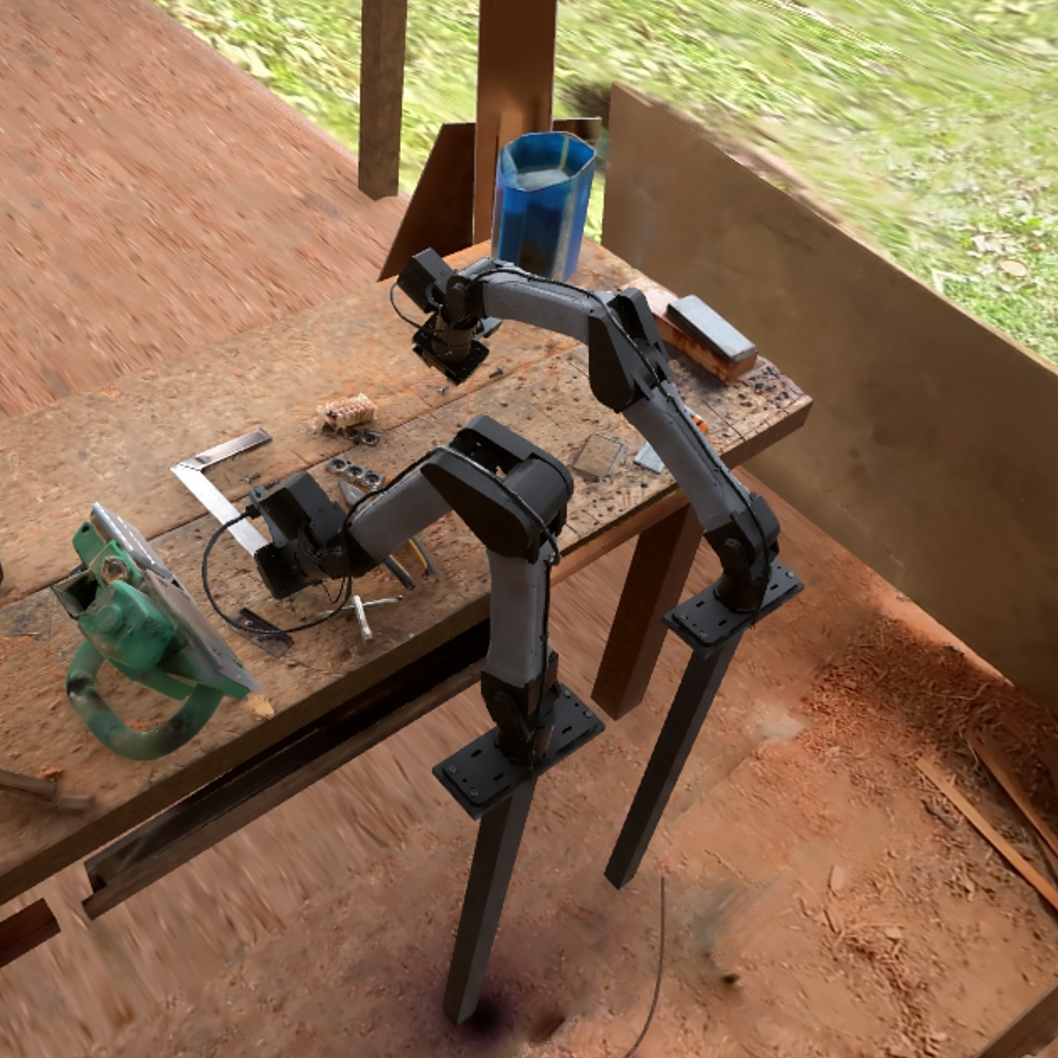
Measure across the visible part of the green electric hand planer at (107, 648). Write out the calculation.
Physical span ≈ 17.6 cm
Edges: (65, 681), (186, 588)
Span in pixels = √((186 - 65)² + (681 - 588)²) = 153 px
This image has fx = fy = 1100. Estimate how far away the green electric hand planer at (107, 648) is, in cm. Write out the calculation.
Depth = focal length · physical span / span in pixels = 1100 · 17.6 / 153 = 126.5 cm
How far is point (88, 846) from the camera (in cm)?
124.5
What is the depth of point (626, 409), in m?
1.408
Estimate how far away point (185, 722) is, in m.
1.222
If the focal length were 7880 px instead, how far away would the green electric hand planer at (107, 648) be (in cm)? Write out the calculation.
Depth = focal length · physical span / span in pixels = 7880 · 17.6 / 153 = 906.5 cm
